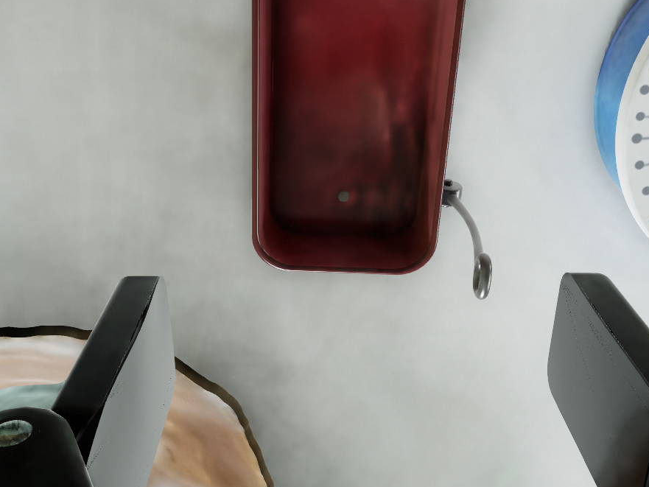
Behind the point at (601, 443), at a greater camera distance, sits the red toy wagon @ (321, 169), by 10.7 cm.
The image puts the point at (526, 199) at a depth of 24.5 cm.
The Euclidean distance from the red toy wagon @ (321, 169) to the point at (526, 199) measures 7.3 cm.
